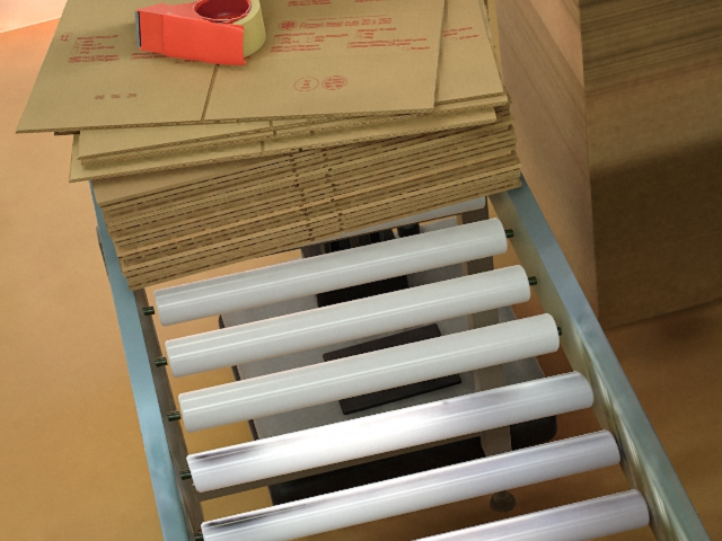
(1) Find the depth of the red tape dispenser seen at (221, 37).
(A) 2.5 meters
(B) 3.7 meters
Solution: A
(2) what's the real distance the flat brown cardboard box seen at (485, 104) to the silver roller conveyor seen at (245, 290)
(A) 1.6 meters
(B) 0.4 meters
(C) 0.8 meters
(D) 0.2 meters
Solution: B
(3) How much depth separates point (402, 214) from point (522, 140)?
(A) 0.8 meters
(B) 1.7 meters
(C) 1.2 meters
Solution: C
(4) Work out how far the silver roller conveyor seen at (245, 290) is from the camera's viewpoint.
(A) 4.1 meters
(B) 2.5 meters
Solution: B
(5) Find the depth of the flat brown cardboard box seen at (485, 104).
(A) 2.4 meters
(B) 1.3 meters
Solution: A
